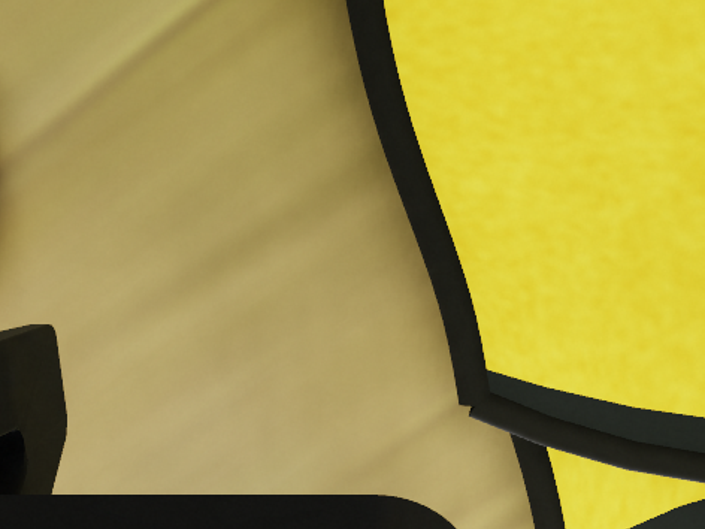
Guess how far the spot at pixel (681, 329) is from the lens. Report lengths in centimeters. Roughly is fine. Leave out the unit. 22
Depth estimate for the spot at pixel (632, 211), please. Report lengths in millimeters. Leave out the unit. 209
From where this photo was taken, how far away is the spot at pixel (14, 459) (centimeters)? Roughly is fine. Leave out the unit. 16
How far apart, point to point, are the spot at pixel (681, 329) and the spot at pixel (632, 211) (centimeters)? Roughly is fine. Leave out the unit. 2
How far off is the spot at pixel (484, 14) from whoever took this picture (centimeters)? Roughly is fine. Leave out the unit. 20
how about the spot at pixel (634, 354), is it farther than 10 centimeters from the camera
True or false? true
